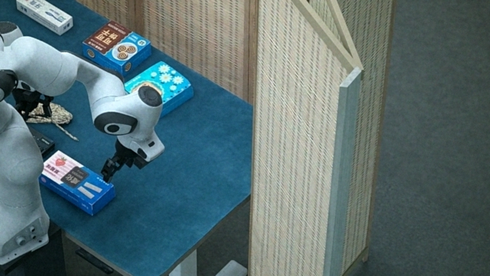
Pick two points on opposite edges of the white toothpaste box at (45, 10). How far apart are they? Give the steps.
Physical span ≈ 7.0 cm
Edges: (38, 22), (50, 3)
Span in the image = √((50 - 38)² + (22 - 3)²) = 22 px
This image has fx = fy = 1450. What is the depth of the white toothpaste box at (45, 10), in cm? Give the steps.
Distance from the camera = focal length · physical span / span in the image = 1450 · 7.0 / 22 = 461.4 cm
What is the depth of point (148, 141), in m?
3.800
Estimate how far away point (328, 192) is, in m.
3.452
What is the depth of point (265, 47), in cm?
351.1
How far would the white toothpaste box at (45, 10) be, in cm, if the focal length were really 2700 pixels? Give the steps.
Distance from the camera = focal length · physical span / span in the image = 2700 · 7.0 / 22 = 859.1 cm
